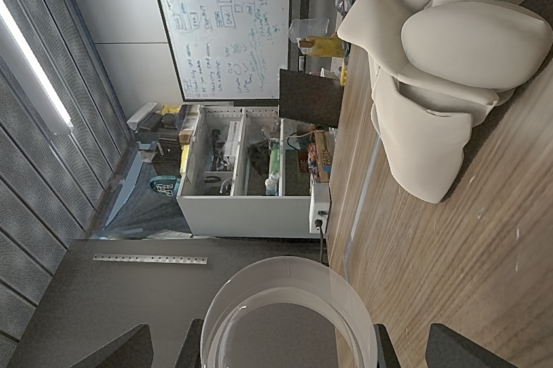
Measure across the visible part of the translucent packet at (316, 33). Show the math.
Actual span ≈ 9.6 cm
Endpoints: (315, 56), (317, 18)
Span in the image = sqrt((317 - 315)^2 + (56 - 18)^2) = 38 px
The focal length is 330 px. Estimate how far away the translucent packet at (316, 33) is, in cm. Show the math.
Distance from the camera = focal length * actual span / span in the image = 330 * 9.6 / 38 = 83.4 cm
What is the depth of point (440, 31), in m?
0.17
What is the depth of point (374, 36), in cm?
21.3
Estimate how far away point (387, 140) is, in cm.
25.8
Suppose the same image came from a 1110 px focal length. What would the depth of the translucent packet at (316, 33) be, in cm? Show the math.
Distance from the camera = focal length * actual span / span in the image = 1110 * 9.6 / 38 = 280.4 cm
